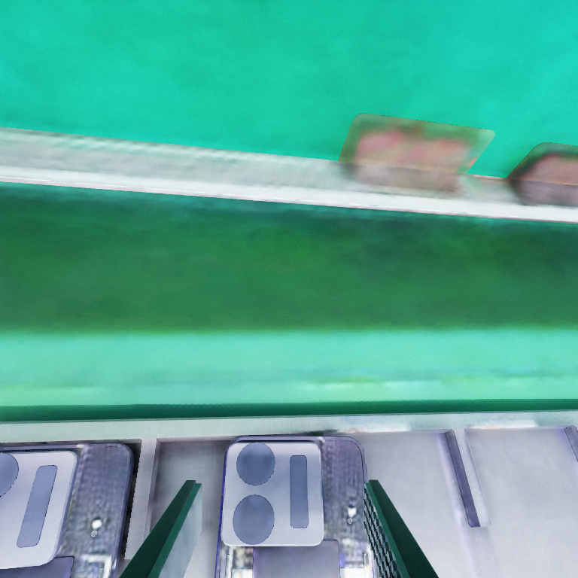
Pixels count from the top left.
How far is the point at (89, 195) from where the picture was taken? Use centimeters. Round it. ~29 cm.
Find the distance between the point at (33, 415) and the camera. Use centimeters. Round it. ~20 cm.
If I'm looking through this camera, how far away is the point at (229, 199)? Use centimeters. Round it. ~32 cm.
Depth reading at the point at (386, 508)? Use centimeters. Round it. ~13 cm.
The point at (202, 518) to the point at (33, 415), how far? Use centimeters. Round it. ~12 cm.
